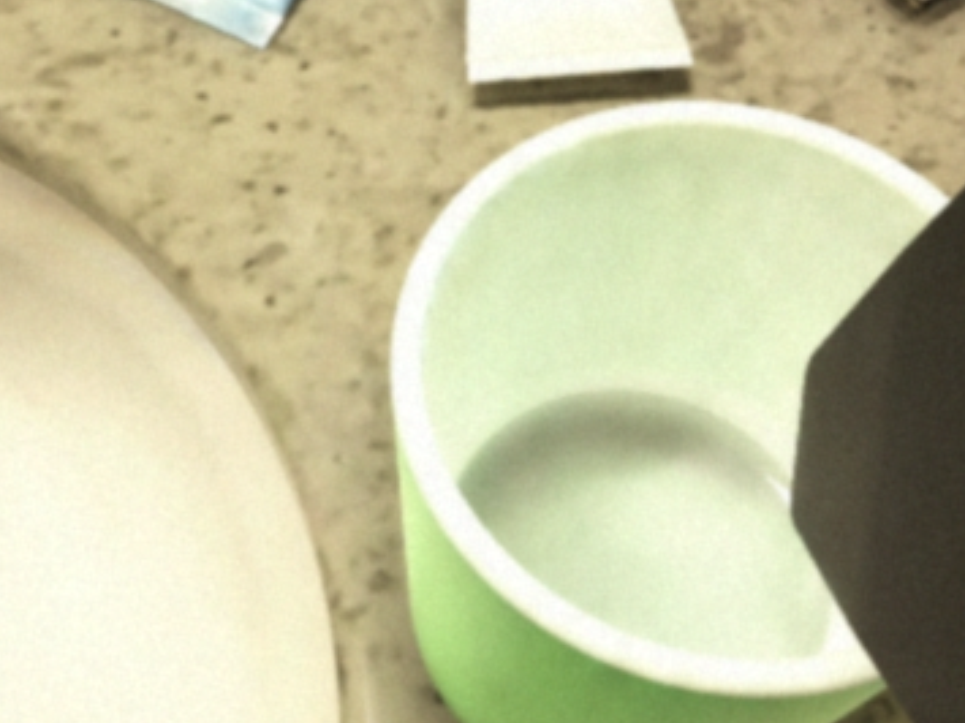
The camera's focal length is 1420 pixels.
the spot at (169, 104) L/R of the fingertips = left
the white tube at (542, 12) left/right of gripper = right
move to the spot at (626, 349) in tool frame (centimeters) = right 4.2 / down 4.7 / forward 12.8
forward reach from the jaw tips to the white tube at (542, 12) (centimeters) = 20.5
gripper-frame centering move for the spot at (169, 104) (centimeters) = left 4.0 / down 2.4
